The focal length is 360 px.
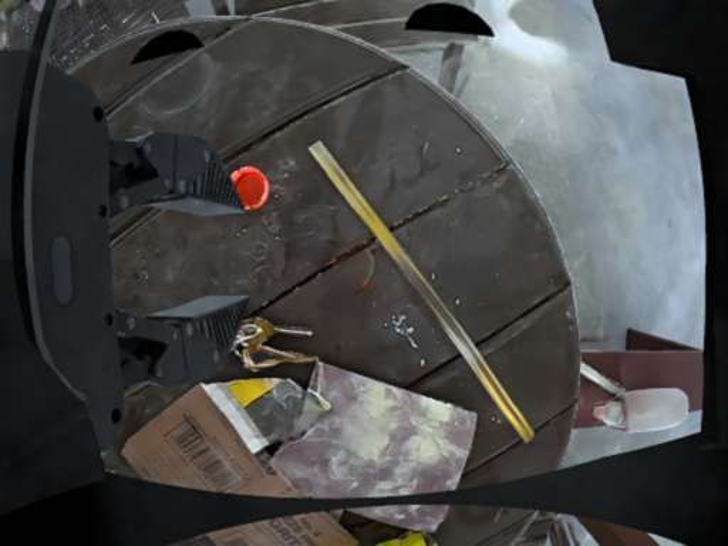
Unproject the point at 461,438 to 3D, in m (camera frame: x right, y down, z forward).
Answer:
(0.074, 0.126, 0.250)

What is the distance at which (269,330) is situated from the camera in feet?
0.83

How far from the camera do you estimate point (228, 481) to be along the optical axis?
0.26 metres

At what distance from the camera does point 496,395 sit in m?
0.27

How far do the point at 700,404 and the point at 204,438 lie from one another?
3.472 ft

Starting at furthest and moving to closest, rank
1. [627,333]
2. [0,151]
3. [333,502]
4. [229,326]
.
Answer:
[627,333] → [229,326] → [0,151] → [333,502]

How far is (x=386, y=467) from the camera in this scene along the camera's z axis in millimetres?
248

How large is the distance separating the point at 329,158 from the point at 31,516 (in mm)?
260

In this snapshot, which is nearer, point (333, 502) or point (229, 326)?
point (333, 502)

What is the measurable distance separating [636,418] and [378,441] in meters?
0.56

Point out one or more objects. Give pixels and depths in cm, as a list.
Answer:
- torn wrapper (263, 404): 25.7 cm
- yellow strip (343, 186): 25.4 cm
- bottle (666, 408): 49.5 cm

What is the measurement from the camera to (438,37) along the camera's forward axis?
1.809ft

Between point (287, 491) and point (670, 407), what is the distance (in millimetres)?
707

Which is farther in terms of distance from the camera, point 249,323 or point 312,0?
point 312,0

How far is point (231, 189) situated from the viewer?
0.579 feet

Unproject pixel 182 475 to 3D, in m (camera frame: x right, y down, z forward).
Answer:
(-0.160, 0.179, 0.259)

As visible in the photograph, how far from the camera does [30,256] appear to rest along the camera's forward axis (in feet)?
0.06

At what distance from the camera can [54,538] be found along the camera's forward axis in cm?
0.9
